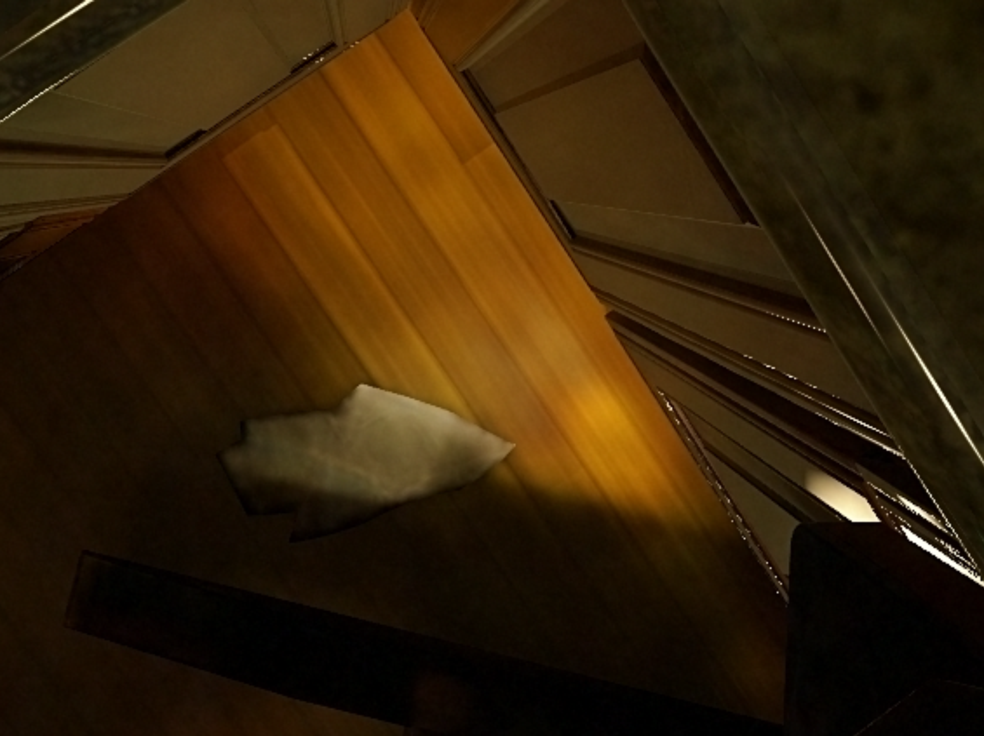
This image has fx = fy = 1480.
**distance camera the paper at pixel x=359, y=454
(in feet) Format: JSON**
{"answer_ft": 4.3}

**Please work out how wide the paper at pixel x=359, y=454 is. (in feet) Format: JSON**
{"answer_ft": 0.4}

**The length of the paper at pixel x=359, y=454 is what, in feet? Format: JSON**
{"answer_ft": 0.7}

